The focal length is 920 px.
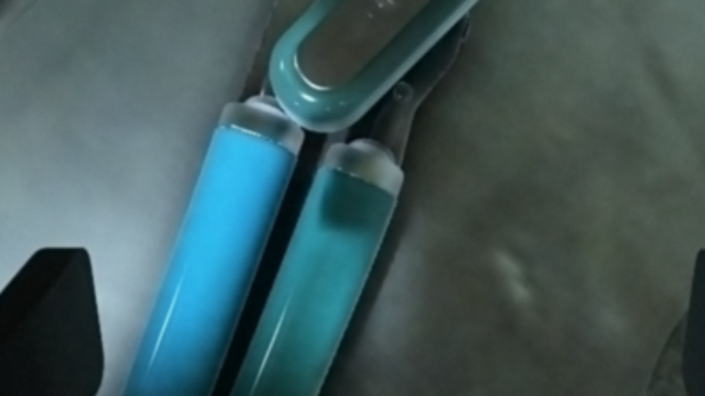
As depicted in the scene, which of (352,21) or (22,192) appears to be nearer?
(352,21)

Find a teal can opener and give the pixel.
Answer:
(377, 0)

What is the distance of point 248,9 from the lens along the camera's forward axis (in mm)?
269

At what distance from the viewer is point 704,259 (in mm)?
123

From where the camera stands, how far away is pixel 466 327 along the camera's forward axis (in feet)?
0.835

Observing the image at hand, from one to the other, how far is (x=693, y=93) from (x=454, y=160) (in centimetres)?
7.3

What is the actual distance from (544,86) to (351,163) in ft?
0.221

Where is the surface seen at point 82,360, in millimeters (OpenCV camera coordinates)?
(-37, 22, 128)

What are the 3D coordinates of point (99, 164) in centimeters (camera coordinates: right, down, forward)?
(-7.1, -0.9, 26.2)

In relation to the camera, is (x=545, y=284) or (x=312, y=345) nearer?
(x=312, y=345)

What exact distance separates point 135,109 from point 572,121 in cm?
12.5

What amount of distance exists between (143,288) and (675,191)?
5.98 inches

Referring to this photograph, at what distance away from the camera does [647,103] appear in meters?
0.264

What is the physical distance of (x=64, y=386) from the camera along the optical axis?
0.396 ft

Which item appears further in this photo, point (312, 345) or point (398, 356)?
point (398, 356)

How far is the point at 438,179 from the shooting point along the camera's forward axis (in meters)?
0.261

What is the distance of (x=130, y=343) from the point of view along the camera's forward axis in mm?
255

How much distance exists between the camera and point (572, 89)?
265 millimetres
